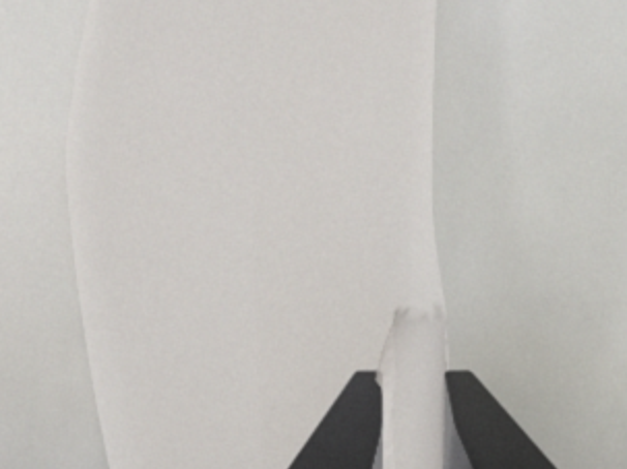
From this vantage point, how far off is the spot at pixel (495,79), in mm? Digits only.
114

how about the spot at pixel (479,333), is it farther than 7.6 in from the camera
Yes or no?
No.

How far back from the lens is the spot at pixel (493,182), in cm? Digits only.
11.4

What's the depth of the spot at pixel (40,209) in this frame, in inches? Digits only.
4.9

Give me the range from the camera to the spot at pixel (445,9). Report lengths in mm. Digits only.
115

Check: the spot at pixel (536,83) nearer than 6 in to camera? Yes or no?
Yes.

